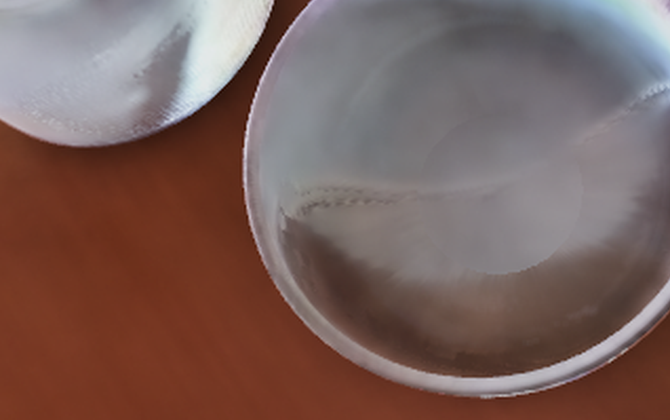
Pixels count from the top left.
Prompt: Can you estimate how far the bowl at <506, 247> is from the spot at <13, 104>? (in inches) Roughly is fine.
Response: approx. 6 inches

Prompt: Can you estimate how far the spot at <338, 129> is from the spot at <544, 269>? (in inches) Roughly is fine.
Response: approx. 3 inches

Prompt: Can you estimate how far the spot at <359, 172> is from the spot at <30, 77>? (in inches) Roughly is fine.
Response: approx. 4 inches

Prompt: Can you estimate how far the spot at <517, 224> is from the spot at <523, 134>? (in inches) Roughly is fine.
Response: approx. 1 inch

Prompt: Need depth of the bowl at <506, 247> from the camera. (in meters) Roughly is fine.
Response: approx. 0.29 meters

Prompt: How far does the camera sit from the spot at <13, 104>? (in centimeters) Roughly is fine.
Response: approx. 31 centimeters

